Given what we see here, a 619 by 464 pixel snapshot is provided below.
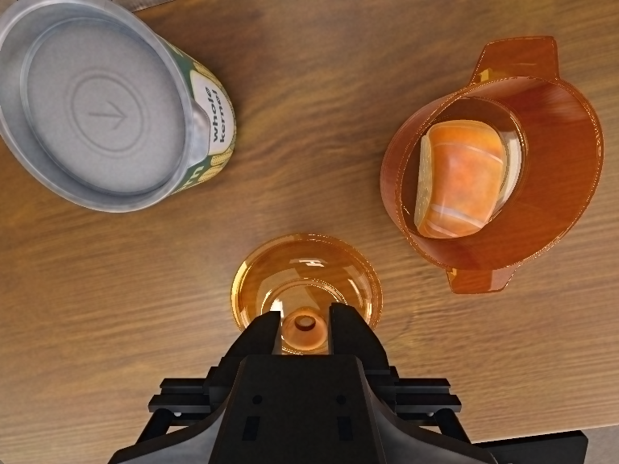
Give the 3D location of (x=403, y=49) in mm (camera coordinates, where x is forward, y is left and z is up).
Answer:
(127, -46, 89)

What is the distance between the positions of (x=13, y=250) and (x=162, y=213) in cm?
10.2

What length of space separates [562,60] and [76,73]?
20.9 centimetres

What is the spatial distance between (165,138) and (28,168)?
4.8 cm

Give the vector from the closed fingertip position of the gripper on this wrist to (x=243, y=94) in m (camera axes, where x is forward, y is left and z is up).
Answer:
(0.004, 0.032, 0.117)

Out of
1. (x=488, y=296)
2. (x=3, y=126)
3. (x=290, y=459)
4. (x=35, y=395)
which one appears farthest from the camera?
(x=35, y=395)

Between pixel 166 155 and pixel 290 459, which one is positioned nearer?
pixel 290 459

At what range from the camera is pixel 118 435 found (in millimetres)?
223

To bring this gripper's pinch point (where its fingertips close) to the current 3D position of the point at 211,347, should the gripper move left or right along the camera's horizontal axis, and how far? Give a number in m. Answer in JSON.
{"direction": "left", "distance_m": 0.069}

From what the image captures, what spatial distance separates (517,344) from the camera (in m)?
0.187

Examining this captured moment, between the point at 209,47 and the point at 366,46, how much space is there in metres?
0.077

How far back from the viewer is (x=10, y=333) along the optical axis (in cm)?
18.8

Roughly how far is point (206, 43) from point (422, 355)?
9.22 inches

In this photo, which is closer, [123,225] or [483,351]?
[123,225]

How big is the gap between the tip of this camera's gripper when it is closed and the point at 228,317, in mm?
75

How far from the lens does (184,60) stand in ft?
0.312

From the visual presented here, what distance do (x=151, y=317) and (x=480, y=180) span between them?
213 mm

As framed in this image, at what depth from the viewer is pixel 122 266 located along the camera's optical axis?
16.9 cm

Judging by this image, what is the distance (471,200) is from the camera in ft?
0.385

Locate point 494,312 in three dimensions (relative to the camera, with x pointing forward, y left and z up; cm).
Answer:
(17.8, -12.6, -5.4)

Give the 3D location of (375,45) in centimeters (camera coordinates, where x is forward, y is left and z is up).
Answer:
(12.7, -3.2, 9.0)

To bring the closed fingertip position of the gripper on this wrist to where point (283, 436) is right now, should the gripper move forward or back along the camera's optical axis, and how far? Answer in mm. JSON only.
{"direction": "back", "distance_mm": 87}

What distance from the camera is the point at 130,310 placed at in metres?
0.180

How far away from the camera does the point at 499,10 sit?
0.122 metres

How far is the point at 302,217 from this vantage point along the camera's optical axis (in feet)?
0.513

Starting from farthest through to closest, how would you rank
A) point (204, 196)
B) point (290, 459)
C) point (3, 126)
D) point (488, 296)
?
1. point (488, 296)
2. point (204, 196)
3. point (3, 126)
4. point (290, 459)

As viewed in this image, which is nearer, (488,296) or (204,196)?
(204,196)
